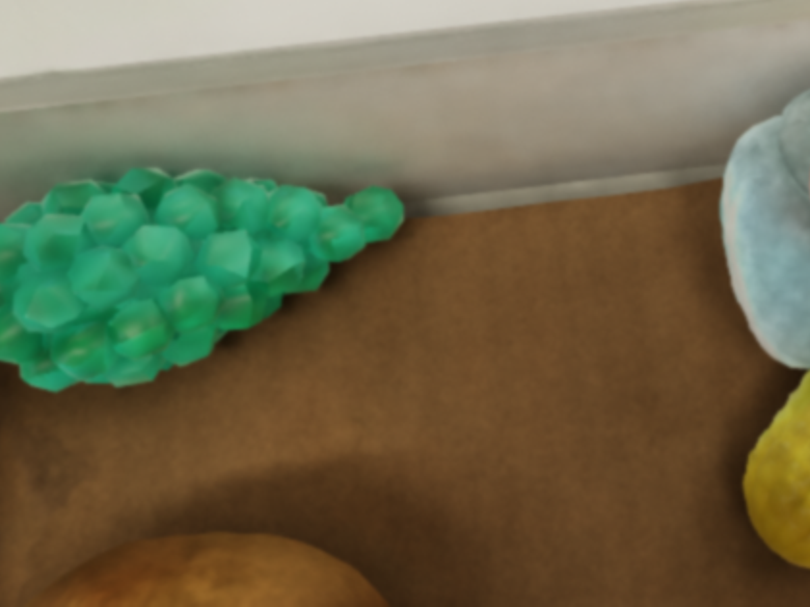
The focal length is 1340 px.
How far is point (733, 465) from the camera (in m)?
0.248
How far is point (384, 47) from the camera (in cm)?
17.5
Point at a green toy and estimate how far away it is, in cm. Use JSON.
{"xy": [107, 301], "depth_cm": 22.3}
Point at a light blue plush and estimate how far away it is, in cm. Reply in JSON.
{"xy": [803, 263], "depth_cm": 22.0}
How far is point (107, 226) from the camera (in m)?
0.226
